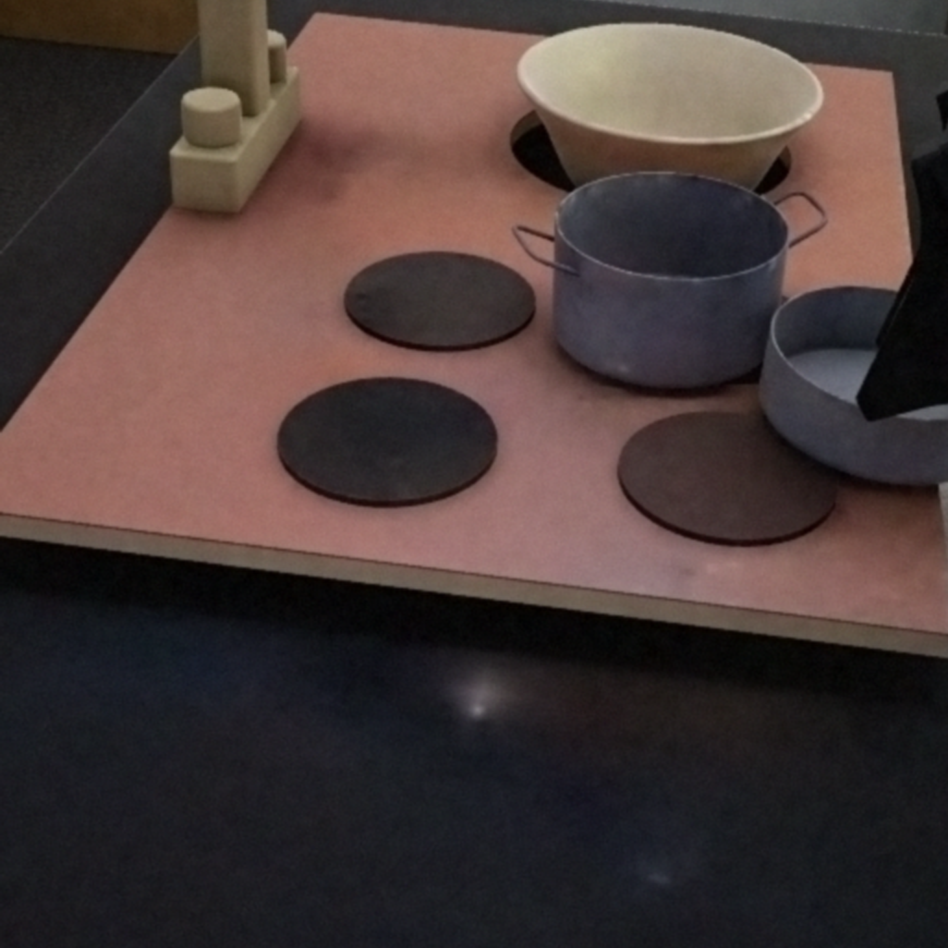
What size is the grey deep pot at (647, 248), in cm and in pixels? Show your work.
True size ≈ 12.0 cm
Edge pixels: (534, 260), (781, 296)
Size in pixels = √((781 − 534)² + (296 − 260)²) = 250 px
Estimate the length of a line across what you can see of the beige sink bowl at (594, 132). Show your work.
True size ≈ 17.0 cm
Edge pixels: (530, 104), (818, 110)
Size in pixels = √((818 − 530)² + (110 − 104)²) = 288 px
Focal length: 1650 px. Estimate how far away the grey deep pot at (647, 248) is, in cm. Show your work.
Distance = focal length × true size / size in pixels = 1650 × 12.0 / 250 = 79.2 cm
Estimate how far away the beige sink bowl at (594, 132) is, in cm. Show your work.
Distance = focal length × true size / size in pixels = 1650 × 17.0 / 288 = 97.4 cm
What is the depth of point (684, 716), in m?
0.66
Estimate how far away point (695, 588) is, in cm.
66.6
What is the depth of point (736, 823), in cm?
61.8
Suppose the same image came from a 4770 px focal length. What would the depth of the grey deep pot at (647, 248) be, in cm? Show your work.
Distance = focal length × true size / size in pixels = 4770 × 12.0 / 250 = 229.0 cm
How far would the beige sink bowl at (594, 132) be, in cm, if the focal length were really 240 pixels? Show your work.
Distance = focal length × true size / size in pixels = 240 × 17.0 / 288 = 14.2 cm
